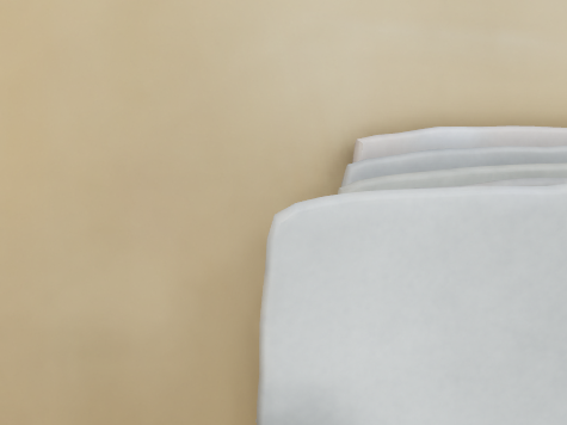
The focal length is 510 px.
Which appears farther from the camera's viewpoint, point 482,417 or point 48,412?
point 48,412

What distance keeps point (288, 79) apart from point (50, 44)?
99mm

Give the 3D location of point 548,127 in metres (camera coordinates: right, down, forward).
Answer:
(0.107, -0.034, 0.210)

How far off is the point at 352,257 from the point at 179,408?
0.429ft

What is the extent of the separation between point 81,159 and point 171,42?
0.203ft

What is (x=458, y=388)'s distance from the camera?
0.16m

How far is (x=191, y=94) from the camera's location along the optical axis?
0.21 m

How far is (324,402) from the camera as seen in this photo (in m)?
0.15

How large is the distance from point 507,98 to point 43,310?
219mm

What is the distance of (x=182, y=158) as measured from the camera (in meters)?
0.22

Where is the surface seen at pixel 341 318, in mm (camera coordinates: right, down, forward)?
(17, 31, 148)

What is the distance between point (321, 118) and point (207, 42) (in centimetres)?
5.7

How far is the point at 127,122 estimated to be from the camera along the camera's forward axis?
8.43 inches

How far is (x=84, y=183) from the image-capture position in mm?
217

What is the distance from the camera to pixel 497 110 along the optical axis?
0.22m

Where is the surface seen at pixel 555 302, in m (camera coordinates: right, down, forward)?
(0.084, 0.028, 0.158)

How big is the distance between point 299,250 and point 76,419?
0.15 meters

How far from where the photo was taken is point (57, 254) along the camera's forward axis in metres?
0.22

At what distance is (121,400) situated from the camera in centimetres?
22.7
